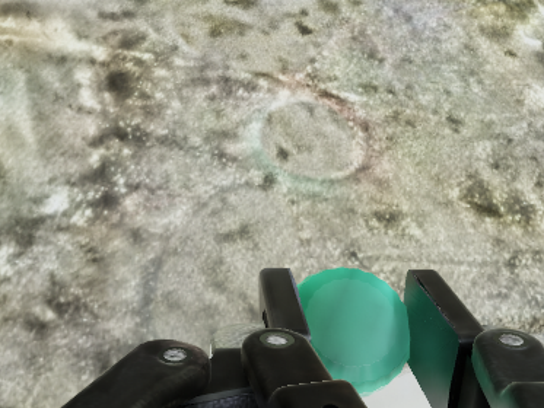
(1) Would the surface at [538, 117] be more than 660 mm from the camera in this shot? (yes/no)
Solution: no
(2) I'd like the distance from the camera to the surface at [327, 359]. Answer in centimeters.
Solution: 16.3 cm
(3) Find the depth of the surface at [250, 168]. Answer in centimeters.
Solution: 26.0 cm
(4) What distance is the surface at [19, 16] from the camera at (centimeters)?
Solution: 28.7 cm
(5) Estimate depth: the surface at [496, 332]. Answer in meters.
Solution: 0.134 m
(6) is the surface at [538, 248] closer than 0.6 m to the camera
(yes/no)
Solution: yes
